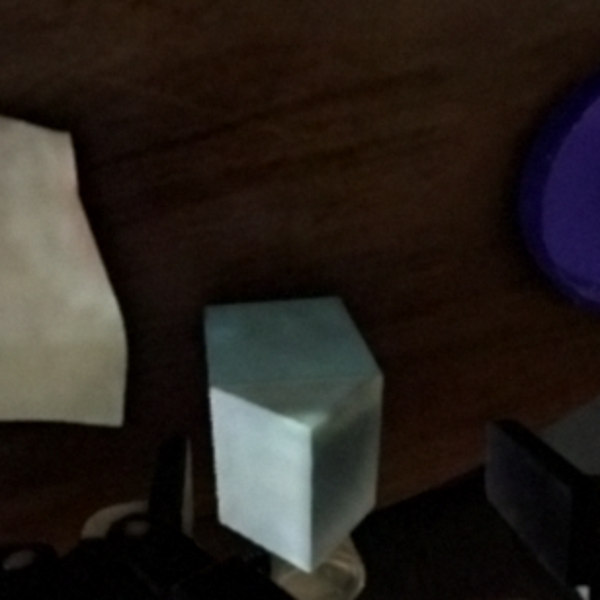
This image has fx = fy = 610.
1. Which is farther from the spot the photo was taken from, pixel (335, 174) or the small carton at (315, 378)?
Pixel (335, 174)
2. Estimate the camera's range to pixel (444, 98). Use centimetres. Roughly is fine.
21 centimetres
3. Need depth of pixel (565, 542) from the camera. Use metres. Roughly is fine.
0.13 metres
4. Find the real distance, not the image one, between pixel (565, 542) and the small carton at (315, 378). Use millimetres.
75 millimetres
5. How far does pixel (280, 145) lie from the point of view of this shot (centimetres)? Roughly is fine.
20 centimetres
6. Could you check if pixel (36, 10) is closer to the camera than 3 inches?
No
